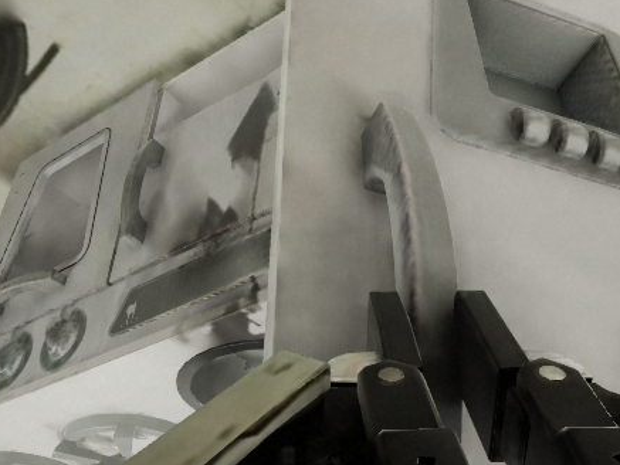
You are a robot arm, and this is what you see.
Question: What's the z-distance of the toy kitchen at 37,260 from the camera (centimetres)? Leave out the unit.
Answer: 77.4

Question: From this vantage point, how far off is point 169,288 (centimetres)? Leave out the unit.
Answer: 58.1

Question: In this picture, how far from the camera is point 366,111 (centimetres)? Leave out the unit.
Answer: 25.1

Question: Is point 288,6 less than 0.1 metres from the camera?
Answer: No

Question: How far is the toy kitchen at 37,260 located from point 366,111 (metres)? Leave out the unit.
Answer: 0.618

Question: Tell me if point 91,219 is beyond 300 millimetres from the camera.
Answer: Yes

